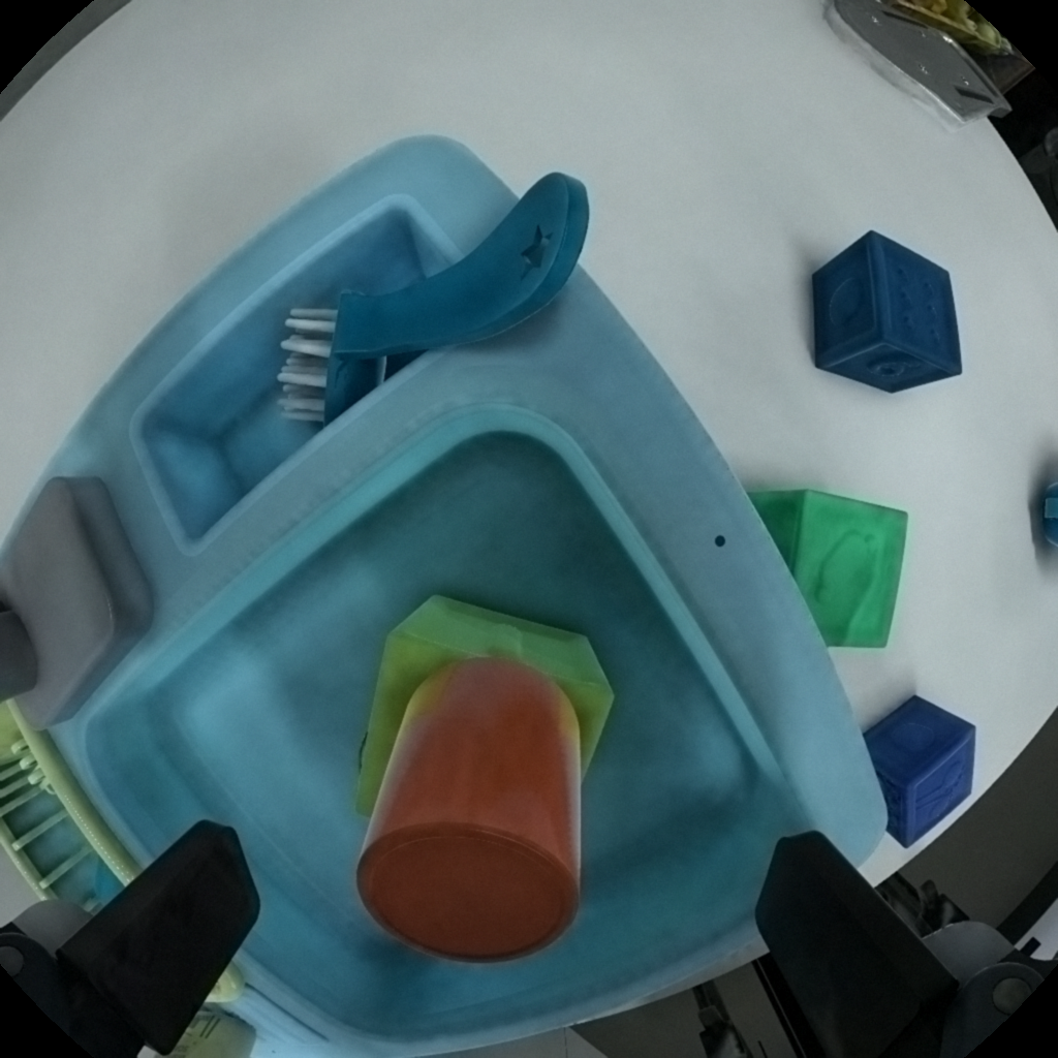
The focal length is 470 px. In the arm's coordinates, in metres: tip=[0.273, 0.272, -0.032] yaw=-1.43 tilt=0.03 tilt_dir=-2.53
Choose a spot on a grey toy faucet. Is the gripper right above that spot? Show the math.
Grey toy faucet: at (79, 562)
Spot straight below the gripper: (510, 756)
Error right in the picture ≈ -0.108 m
Error up in the picture ≈ 0.048 m
Picture right, in the arm's axes = (cos(yaw), sin(yaw)) = (cos(-1.43), sin(-1.43)) = (0.140, -0.990)
Picture up, in the arm's axes = (-sin(yaw), cos(yaw)) = (0.990, 0.140)
Move = error right × picture right + error up × picture up = -0.108 × (0.140, -0.990) + 0.048 × (0.990, 0.140) = (0.032, 0.114) m
Goal = tip + move = (0.273, 0.272) + (0.032, 0.114) = (0.305, 0.386) m
Length of the move = √(0.032² + 0.114²) = 0.118 m
Lined up (within 0.02 m)? 0.118 ≥ 0.02, so no
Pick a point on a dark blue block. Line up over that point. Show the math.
Dark blue block: at (880, 341)
Spot straight below the gripper: (510, 756)
Error right in the picture ≈ 0.145 m
Error up in the picture ≈ 0.127 m
Picture right, in the arm's axes = (cos(yaw), sin(yaw)) = (cos(-1.43), sin(-1.43)) = (0.140, -0.990)
Picture up, in the arm's axes = (-sin(yaw), cos(yaw)) = (0.990, 0.140)
Move = error right × picture right + error up × picture up = 0.145 × (0.140, -0.990) + 0.127 × (0.990, 0.140) = (0.146, -0.126) m
Goal = tip + move = (0.273, 0.272) + (0.146, -0.126) = (0.419, 0.146) m
Length of the move = √(0.146² + (-0.126)²) = 0.193 m
Lined up to begin with (within 0.02 m)? 0.193 ≥ 0.02, so no
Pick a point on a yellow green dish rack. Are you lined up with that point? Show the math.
Yellow green dish rack: at (79, 808)
Spot straight below the gripper: (510, 756)
Error right in the picture ≈ -0.157 m
Error up in the picture ≈ -0.044 m
Picture right, in the arm's axes = (cos(yaw), sin(yaw)) = (cos(-1.43), sin(-1.43)) = (0.140, -0.990)
Picture up, in the arm's axes = (-sin(yaw), cos(yaw)) = (0.990, 0.140)
Move = error right × picture right + error up × picture up = -0.157 × (0.140, -0.990) + (-0.044) × (0.990, 0.140) = (-0.066, 0.149) m
Goal = tip + move = (0.273, 0.272) + (-0.066, 0.149) = (0.207, 0.421) m
Length of the move = √((-0.066)² + 0.149²) = 0.163 m
Lined up (within 0.02 m)? 0.163 ≥ 0.02, so no
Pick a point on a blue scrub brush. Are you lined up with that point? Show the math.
Blue scrub brush: at (501, 285)
Spot straight below the gripper: (510, 756)
Error right in the picture ≈ -0.002 m
Error up in the picture ≈ 0.103 m
Picture right, in the arm's axes = (cos(yaw), sin(yaw)) = (cos(-1.43), sin(-1.43)) = (0.140, -0.990)
Picture up, in the arm's axes = (-sin(yaw), cos(yaw)) = (0.990, 0.140)
Move = error right × picture right + error up × picture up = -0.002 × (0.140, -0.990) + 0.103 × (0.990, 0.140) = (0.102, 0.016) m
Goal = tip + move = (0.273, 0.272) + (0.102, 0.016) = (0.375, 0.288) m
Length of the move = √(0.102² + 0.016²) = 0.103 m
Lined up (within 0.02 m)? 0.103 ≥ 0.02, so no
